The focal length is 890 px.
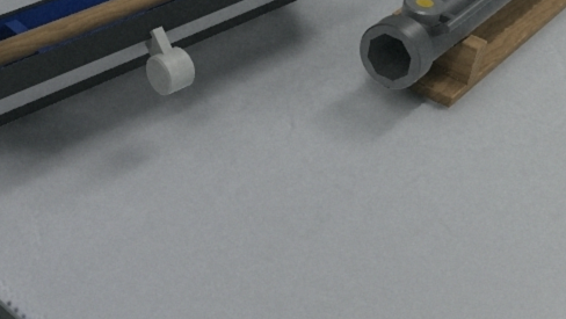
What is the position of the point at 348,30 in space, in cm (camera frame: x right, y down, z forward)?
(4.0, -8.0, 56.5)

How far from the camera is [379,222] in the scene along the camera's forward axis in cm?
43.2

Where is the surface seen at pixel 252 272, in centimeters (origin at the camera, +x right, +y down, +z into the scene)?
(-1.4, 5.0, 39.8)

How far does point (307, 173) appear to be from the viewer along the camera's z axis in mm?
455

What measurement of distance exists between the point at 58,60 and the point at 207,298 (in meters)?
0.127

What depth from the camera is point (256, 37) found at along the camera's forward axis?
549 millimetres

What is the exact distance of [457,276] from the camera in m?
0.410

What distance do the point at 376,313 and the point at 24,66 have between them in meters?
0.188

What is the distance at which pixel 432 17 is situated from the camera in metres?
0.476

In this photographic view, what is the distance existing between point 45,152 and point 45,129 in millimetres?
19

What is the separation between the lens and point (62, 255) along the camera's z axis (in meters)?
0.394

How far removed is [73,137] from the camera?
45.9 centimetres

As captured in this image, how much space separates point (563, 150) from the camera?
0.490m

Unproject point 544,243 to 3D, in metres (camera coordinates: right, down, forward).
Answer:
(0.122, 0.039, 0.433)

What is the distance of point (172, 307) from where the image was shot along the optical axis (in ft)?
1.238
